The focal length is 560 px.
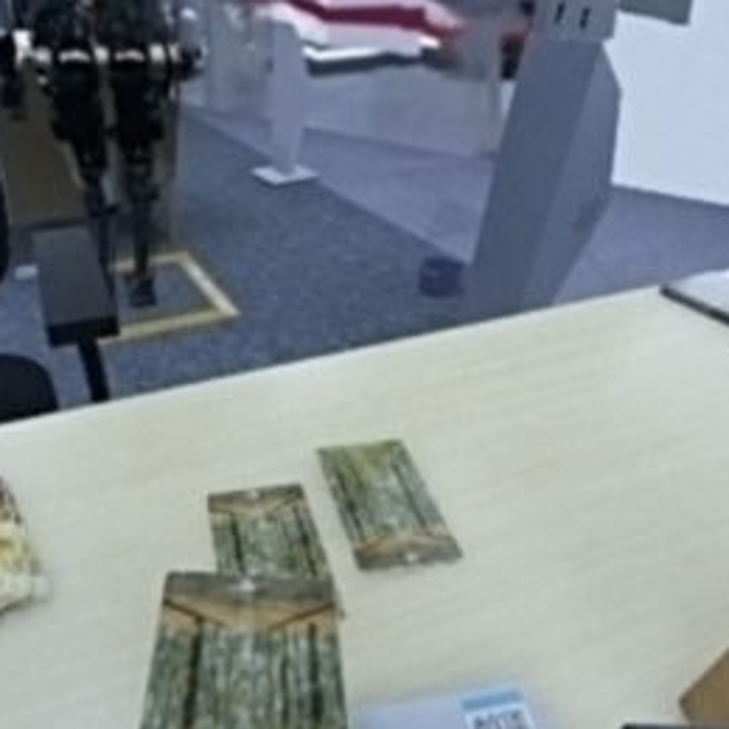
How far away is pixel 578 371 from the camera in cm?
44.5

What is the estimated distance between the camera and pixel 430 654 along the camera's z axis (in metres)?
0.236

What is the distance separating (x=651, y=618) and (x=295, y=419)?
20.4cm

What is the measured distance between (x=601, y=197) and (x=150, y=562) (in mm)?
1610

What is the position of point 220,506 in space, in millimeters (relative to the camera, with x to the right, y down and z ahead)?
(-84, 79, 279)

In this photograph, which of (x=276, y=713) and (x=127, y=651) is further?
(x=127, y=651)

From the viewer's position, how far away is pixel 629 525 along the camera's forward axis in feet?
1.050

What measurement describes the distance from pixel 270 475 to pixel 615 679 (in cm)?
17.9

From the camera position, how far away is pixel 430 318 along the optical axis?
2.089 meters

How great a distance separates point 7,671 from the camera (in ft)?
0.623

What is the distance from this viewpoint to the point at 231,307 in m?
1.987

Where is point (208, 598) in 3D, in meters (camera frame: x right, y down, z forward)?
(-0.051, 0.074, 0.158)

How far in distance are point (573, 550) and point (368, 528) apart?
0.331 ft

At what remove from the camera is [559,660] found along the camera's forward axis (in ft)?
0.806

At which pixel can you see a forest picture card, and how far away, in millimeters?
(396, 506), 299 millimeters

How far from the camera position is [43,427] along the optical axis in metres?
0.309
